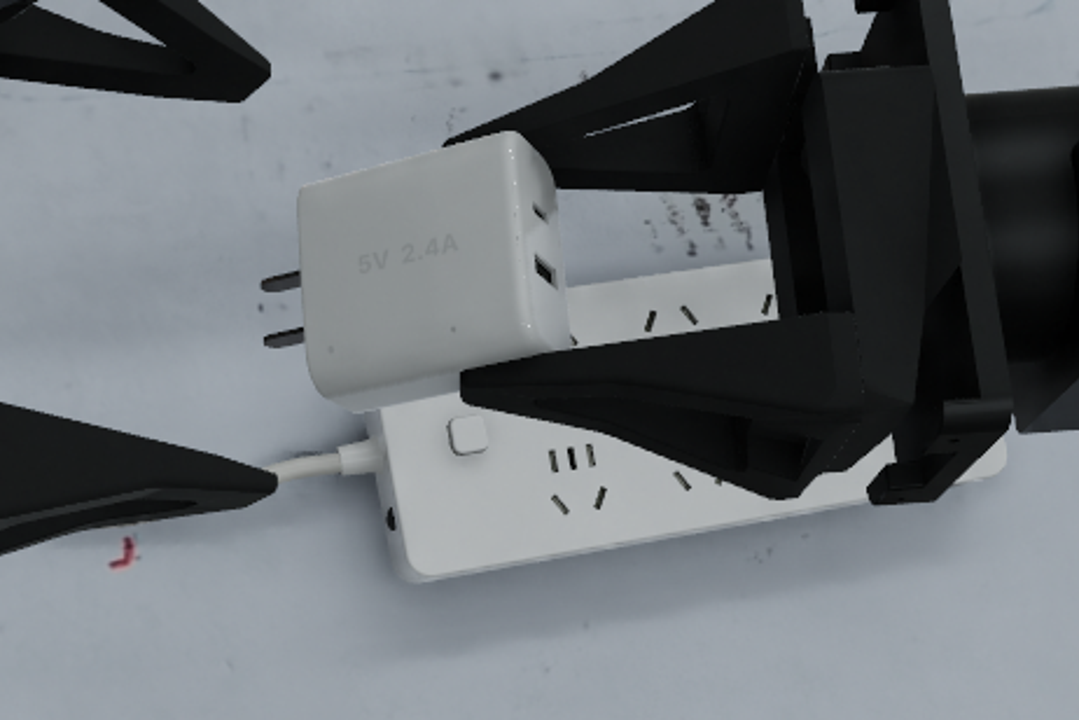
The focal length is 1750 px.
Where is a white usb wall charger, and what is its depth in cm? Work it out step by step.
Location: (461, 298)
Endpoints: (303, 309), (559, 240)
Apparent size = sqrt((559 - 303)^2 + (309 - 240)^2) = 265 px
Real size: about 5.5 cm
Depth = focal length * real size / apparent size = 1750 * 5.5 / 265 = 36.3 cm
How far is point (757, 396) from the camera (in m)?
0.330
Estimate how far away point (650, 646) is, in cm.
59.5
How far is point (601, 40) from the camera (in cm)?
61.6
